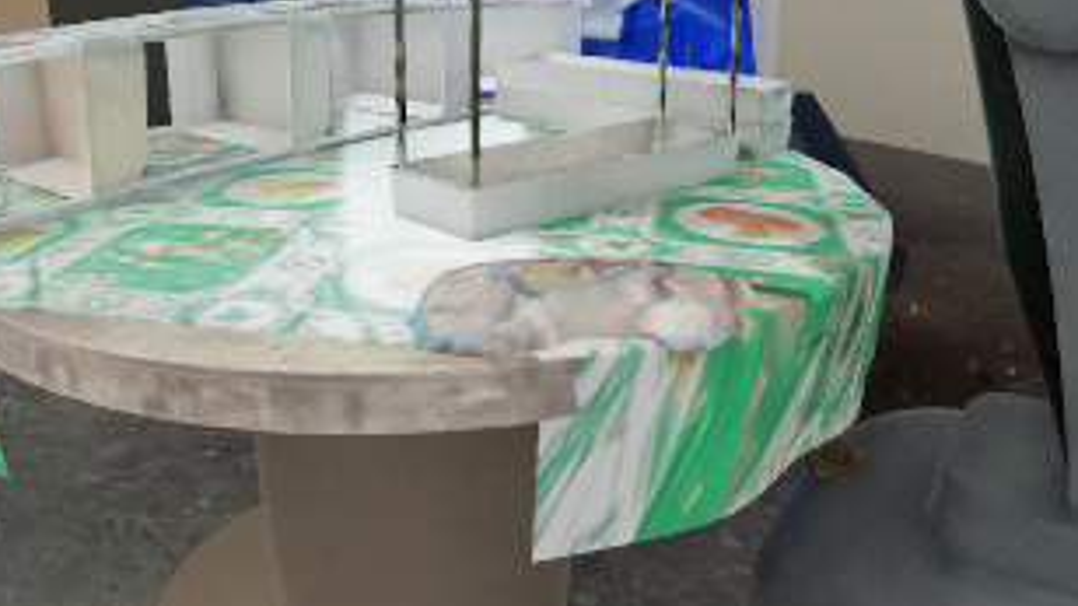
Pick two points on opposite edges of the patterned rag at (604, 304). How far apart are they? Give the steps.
Physical size ≈ 19.5 cm
Edge pixels: (413, 308), (752, 302)
Size in pixels = sqrt((752 - 413)^2 + (308 - 302)^2) = 339 px
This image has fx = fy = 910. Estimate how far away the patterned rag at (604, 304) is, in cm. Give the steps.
Distance = focal length * physical size / size in pixels = 910 * 19.5 / 339 = 52.3 cm
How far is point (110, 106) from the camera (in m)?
0.702
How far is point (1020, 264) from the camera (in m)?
0.631
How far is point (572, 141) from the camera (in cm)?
80.3
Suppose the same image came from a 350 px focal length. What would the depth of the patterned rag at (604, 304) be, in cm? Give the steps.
Distance = focal length * physical size / size in pixels = 350 * 19.5 / 339 = 20.1 cm
